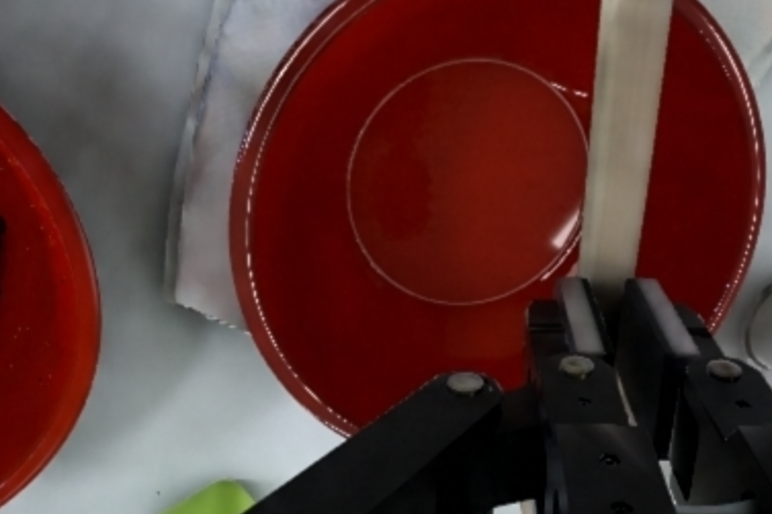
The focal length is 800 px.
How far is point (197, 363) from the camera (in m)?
0.288
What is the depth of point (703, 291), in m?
0.268
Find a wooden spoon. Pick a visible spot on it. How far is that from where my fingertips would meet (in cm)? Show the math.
Where the fingertips would meet: at (601, 315), depth ≈ 17.2 cm
Wooden spoon: at (625, 23), depth ≈ 14.2 cm
Forward = object depth − fingertip depth = 14.2 − 17.2 = -3.0 cm
Right of the fingertips ≈ 0.0 cm
Down from the fingertips ≈ -5.3 cm
Distance = √(forward² + right² + down²) = √((-3.0)² + 0.0² + (-5.3)²) = 6.1 cm
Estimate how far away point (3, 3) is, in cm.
22.8
